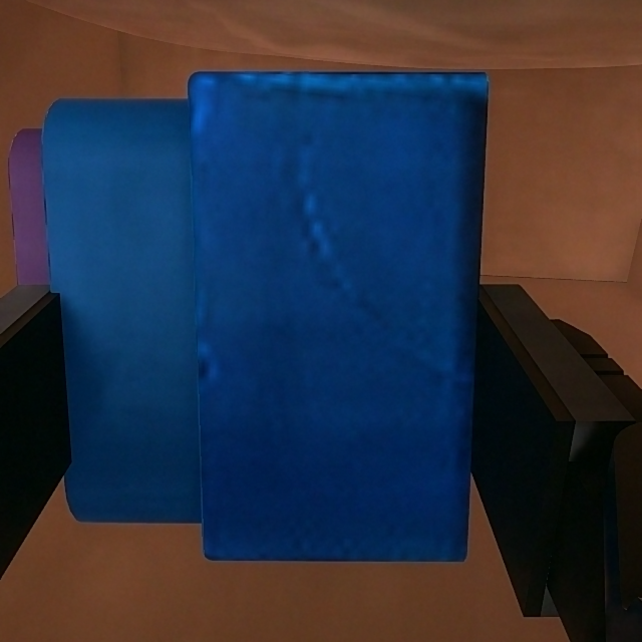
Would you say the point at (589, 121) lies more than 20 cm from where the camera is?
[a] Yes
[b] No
[a] Yes
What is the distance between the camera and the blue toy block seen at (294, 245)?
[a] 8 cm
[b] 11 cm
[a] 8 cm
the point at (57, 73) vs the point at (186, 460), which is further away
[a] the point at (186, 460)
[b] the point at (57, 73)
[b] the point at (57, 73)
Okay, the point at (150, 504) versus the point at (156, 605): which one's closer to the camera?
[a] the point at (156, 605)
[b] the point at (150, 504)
[b] the point at (150, 504)
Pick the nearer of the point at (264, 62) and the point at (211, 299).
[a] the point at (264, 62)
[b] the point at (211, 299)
[b] the point at (211, 299)
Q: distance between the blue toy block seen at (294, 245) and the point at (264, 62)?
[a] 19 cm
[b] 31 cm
[a] 19 cm
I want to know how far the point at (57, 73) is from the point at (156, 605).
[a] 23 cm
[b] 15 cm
[b] 15 cm
